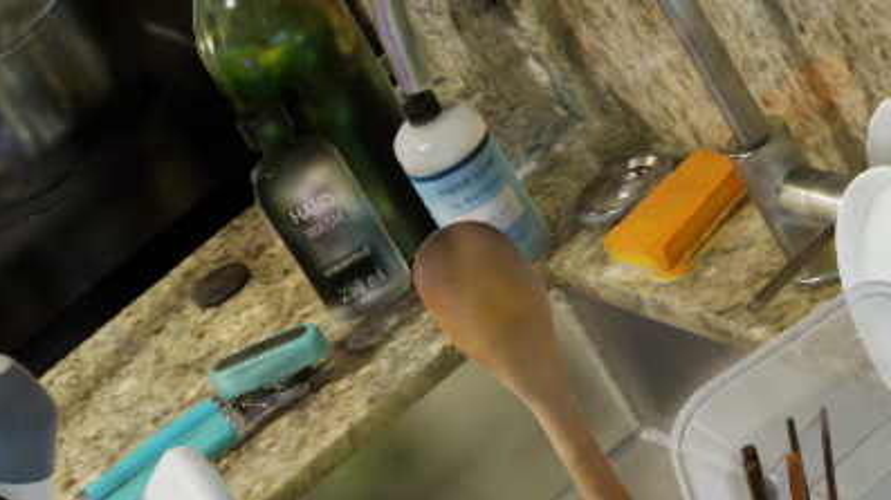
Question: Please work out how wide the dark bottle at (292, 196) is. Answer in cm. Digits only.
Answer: 7

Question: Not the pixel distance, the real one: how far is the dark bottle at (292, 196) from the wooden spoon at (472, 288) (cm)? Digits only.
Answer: 77

